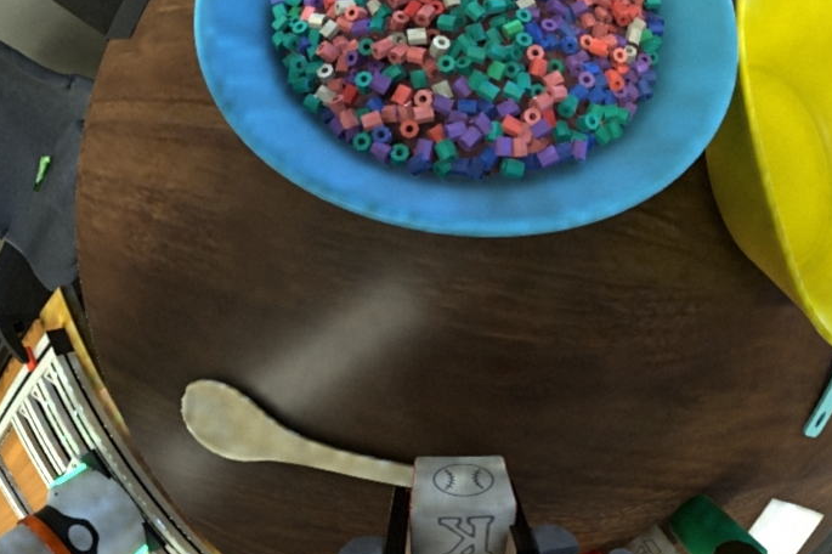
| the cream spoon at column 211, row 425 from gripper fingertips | 0.12 meters. |
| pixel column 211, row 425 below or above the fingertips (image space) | Above. |
